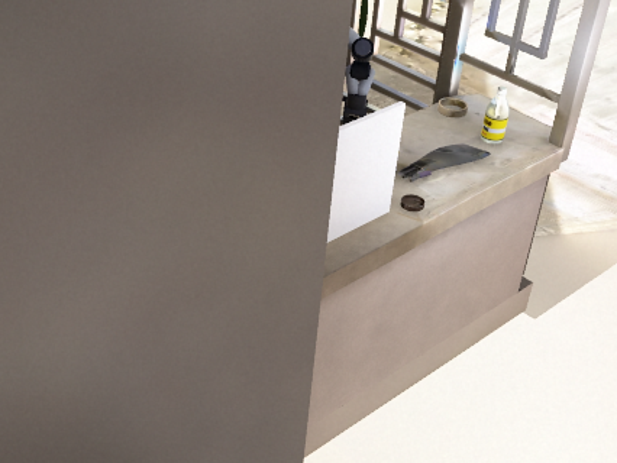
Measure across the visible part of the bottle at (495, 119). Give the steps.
True size ≈ 15.0 cm
Endpoints: (490, 143), (501, 95)
Apparent size = sqrt((501 - 490)^2 + (143 - 95)^2) = 49 px
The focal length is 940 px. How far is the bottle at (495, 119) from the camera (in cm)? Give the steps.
Depth = focal length * true size / apparent size = 940 * 15.0 / 49 = 287.8 cm
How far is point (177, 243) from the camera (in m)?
1.748
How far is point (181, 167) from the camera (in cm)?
166.0
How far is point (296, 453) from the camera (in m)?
2.440
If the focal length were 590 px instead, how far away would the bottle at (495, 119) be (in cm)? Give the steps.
Depth = focal length * true size / apparent size = 590 * 15.0 / 49 = 180.6 cm
